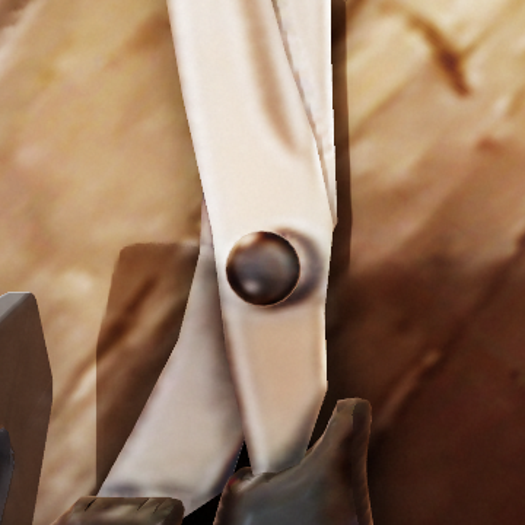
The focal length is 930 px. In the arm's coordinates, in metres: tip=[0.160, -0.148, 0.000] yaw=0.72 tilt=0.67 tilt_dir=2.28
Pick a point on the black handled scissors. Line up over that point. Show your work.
Black handled scissors: pixel (236, 80)
Going straight down, the gripper lands at: (317, 337)
Error right in the image ≈ -0.010 m
Error up in the image ≈ 0.031 m
Image right, in the arm's axes = (cos(yaw), sin(yaw)) = (cos(0.72), sin(0.72)) = (0.752, 0.659)
Image up, in the arm's axes = (-sin(yaw), cos(yaw)) = (-0.659, 0.752)
Move = error right × image right + error up × image up = -0.010 × (0.752, 0.659) + 0.031 × (-0.659, 0.752) = (-0.028, 0.017) m
Target = tip + move = (0.160, -0.148) + (-0.028, 0.017) = (0.132, -0.131) m
Distance to move = √((-0.028)² + 0.017²) = 0.033 m
Lined up before the move (within 0.02 m)? 0.033 ≥ 0.02, so no
